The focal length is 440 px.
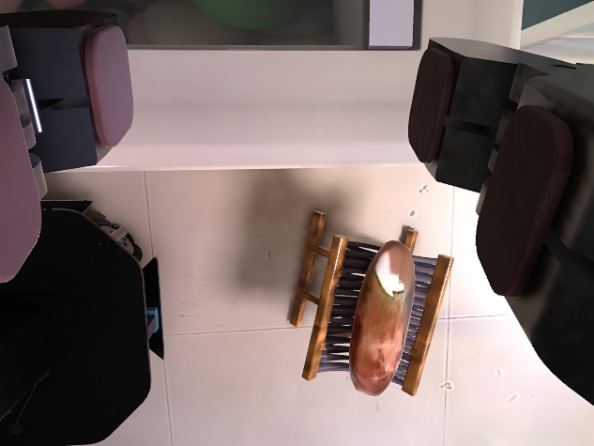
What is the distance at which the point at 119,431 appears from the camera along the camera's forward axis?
1.236m

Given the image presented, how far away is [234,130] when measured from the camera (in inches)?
10.29

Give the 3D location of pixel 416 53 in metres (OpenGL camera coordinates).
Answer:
(0.072, 0.101, -0.260)

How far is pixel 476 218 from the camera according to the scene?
3.855 feet

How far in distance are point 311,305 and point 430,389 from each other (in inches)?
17.55

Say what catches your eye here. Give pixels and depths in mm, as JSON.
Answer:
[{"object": "wooden stool", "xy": [337, 262], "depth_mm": 872}]

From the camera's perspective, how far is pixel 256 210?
44.68 inches

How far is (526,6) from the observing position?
34.1 cm

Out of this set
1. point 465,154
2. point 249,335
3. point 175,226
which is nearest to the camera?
point 465,154

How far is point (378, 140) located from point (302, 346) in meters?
1.031

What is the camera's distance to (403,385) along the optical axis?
95.3 cm

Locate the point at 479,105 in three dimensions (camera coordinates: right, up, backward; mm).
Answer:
(45, 29, -107)

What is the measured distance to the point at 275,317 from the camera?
3.927 ft

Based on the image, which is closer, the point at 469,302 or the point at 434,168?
the point at 434,168

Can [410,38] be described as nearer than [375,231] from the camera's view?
Yes

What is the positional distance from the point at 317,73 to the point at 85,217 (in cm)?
74.3

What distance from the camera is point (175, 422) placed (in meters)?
1.241

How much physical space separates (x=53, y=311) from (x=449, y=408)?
109.1cm
